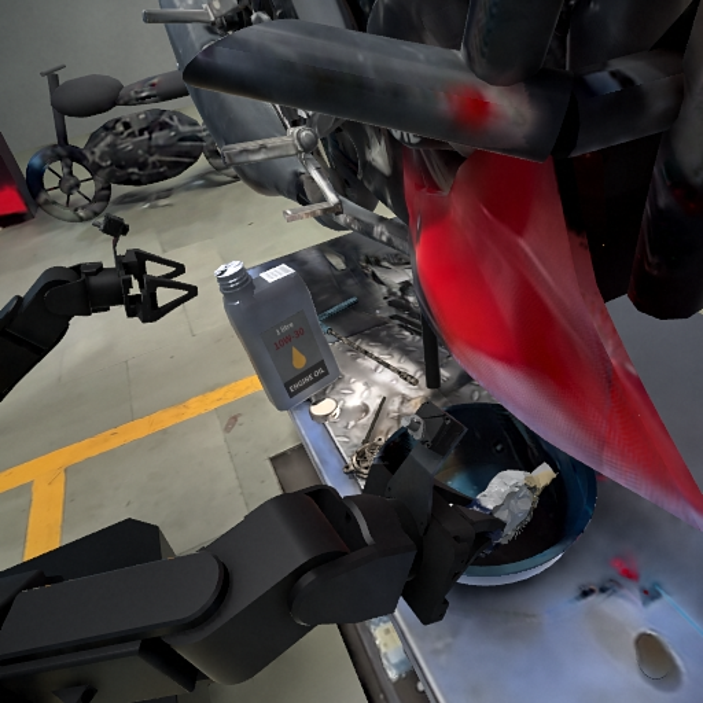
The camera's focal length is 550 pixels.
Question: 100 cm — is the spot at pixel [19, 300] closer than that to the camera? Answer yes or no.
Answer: yes

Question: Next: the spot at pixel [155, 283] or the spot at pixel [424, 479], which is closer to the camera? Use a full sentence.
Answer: Of the two, the spot at pixel [155, 283] and the spot at pixel [424, 479], the one nearest the camera is the spot at pixel [424, 479].

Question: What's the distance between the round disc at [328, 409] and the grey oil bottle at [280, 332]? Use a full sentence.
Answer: The vector from the round disc at [328, 409] to the grey oil bottle at [280, 332] has a length of 12.9 cm.

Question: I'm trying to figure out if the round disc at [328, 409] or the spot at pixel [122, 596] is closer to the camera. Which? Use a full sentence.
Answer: Checking the round disc at [328, 409] against the spot at pixel [122, 596], the one with less depth is the spot at pixel [122, 596].

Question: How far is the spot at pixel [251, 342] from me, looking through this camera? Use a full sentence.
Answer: The camera sees the spot at pixel [251, 342] at a depth of 74.5 cm.

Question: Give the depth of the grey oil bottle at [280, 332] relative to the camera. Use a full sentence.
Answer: Measured from the camera, the grey oil bottle at [280, 332] is 75.9 cm away.

